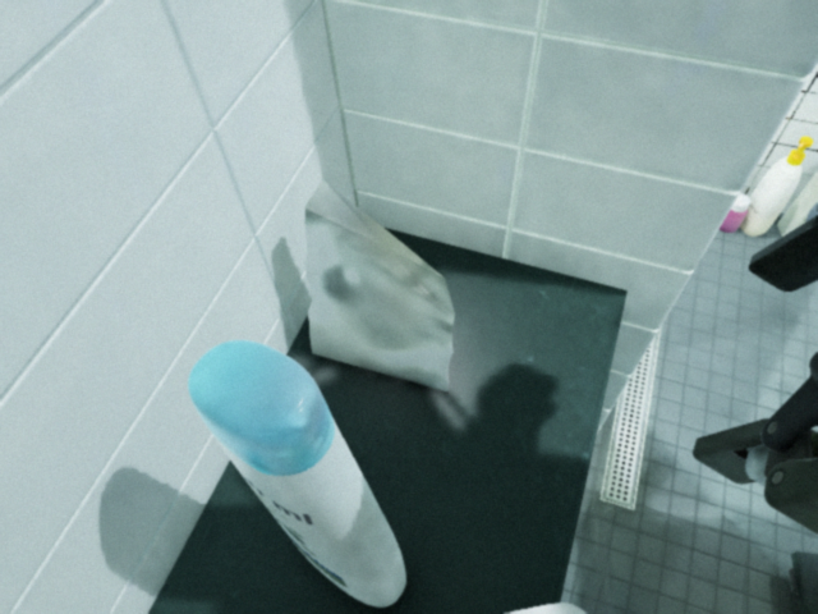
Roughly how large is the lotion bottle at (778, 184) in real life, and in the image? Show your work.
True size: about 29.2 cm
Edges: (745, 233), (810, 137)
Apparent size = sqrt((810 - 745)^2 + (233 - 137)^2) = 116 px
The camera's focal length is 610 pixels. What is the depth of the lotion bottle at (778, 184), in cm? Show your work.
Depth = focal length * true size / apparent size = 610 * 29.2 / 116 = 153.6 cm
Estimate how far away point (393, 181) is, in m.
0.43
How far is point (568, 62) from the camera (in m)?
0.31
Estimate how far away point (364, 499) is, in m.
0.21
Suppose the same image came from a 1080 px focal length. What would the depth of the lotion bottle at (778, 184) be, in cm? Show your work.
Depth = focal length * true size / apparent size = 1080 * 29.2 / 116 = 271.9 cm
